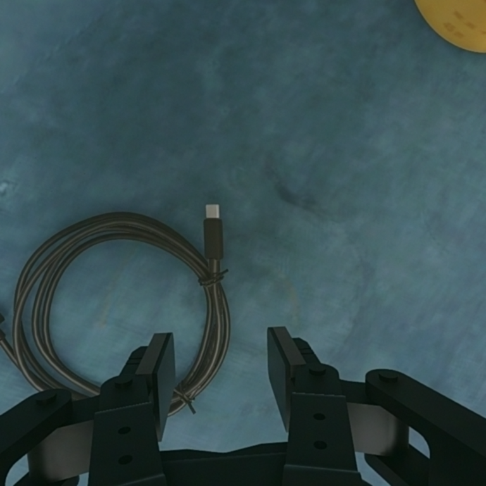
[request] Pixel 19,350 left of the gripper? True or false?
[reply] true
[request] I'm trying to aim at pixel 21,304 — tell me the sideways and up/down shift. (in cm) A rough figure will do.
[reply] left by 10 cm, then up by 1 cm
[request] Forward gap along the gripper's axis between gripper tips and the grey cable near 205,275, in cm? A rough figure will do.
[reply] ~6 cm
[request] fingertips to pixel 195,263 under 20 cm? True or false?
[reply] true
[request] In the wrist view, how should the gripper be shifted to sit in line with the grey cable near 205,275, in cm? A rough figure will do.
[reply] left by 1 cm, then up by 2 cm
[request] Please estimate how far pixel 21,304 lies ahead of the gripper tips along its pointing axis. (in cm) A rough figure will do.
[reply] ~5 cm
